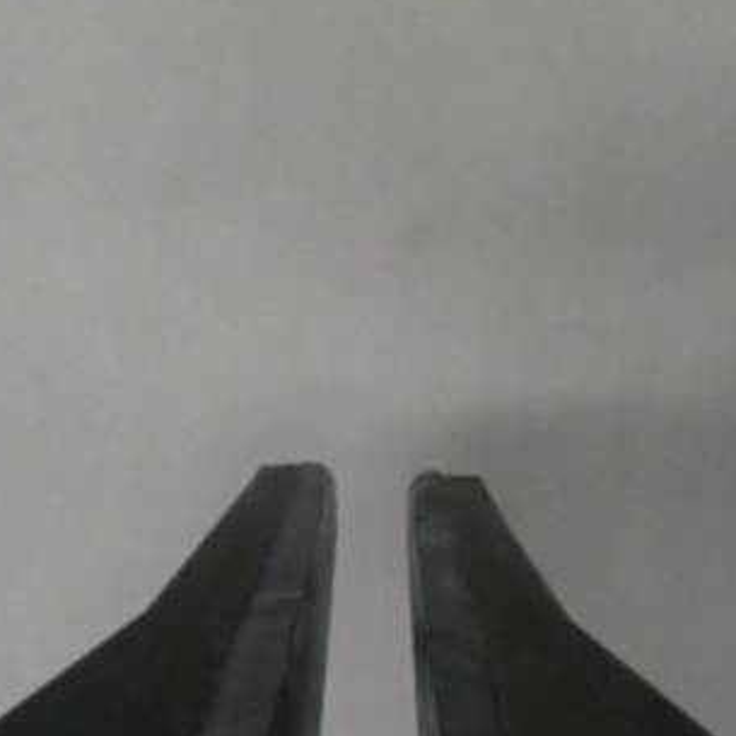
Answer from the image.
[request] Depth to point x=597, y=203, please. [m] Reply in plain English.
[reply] Around 0.179 m.
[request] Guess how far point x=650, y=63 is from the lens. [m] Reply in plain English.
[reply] Maybe 0.174 m.
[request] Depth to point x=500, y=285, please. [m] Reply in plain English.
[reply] Approximately 0.182 m.
